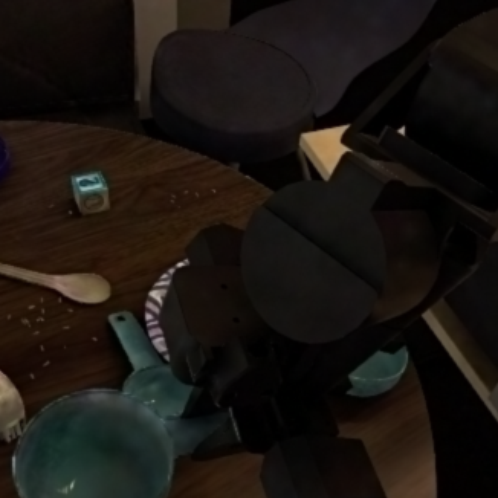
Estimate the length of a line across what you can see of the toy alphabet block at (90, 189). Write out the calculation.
Physical size: about 4.1 cm
Edge pixels: (87, 172), (94, 212)
Apparent size = sqrt((94 - 87)^2 + (212 - 172)^2) = 41 px
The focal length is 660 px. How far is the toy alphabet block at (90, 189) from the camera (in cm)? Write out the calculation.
Distance from the camera = focal length * physical size / apparent size = 660 * 4.1 / 41 = 66.0 cm
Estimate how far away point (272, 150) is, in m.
1.92
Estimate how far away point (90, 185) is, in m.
0.68
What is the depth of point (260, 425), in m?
0.34
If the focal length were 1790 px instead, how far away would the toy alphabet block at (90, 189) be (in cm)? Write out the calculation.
Distance from the camera = focal length * physical size / apparent size = 1790 * 4.1 / 41 = 179.0 cm
